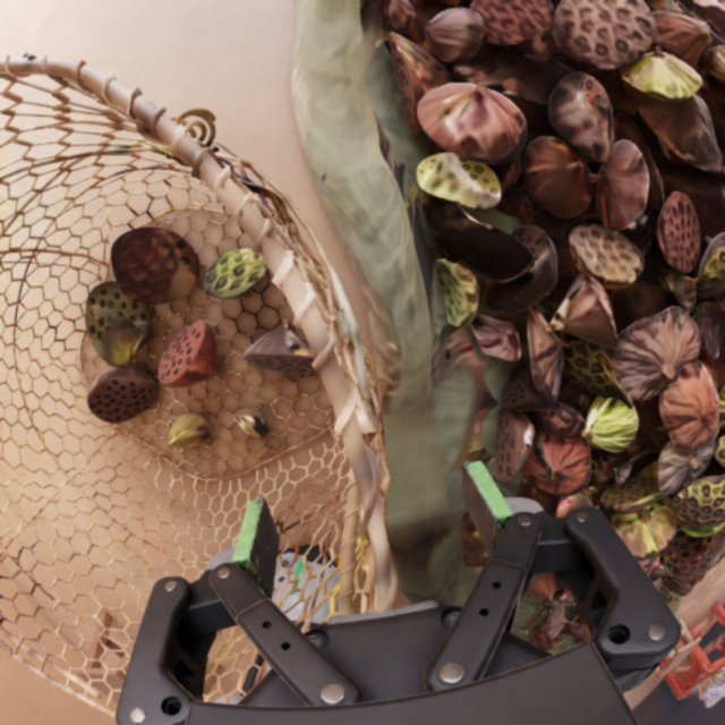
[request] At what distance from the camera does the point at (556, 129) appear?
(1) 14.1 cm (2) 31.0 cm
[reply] 2
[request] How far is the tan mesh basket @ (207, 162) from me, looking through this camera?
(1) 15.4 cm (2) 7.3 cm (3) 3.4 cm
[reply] 2
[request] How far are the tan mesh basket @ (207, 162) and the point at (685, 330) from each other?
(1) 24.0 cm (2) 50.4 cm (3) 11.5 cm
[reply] 2
